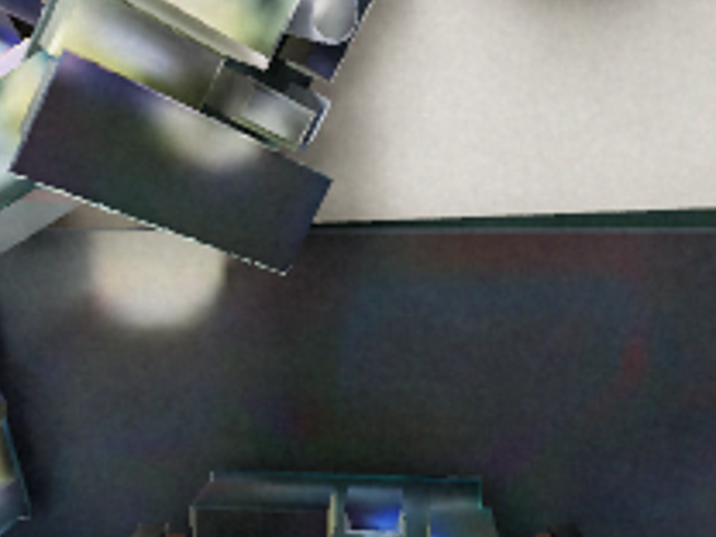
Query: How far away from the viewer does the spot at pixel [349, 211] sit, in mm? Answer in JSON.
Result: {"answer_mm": 134}
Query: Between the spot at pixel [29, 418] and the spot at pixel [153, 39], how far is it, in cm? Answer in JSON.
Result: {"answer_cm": 8.5}
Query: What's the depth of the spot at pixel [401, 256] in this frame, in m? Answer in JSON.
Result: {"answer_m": 0.130}
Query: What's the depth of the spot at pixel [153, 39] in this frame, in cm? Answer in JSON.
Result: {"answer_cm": 9.7}
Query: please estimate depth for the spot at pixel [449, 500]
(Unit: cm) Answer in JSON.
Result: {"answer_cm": 13.0}
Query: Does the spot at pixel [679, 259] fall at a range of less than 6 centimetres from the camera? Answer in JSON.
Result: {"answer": false}
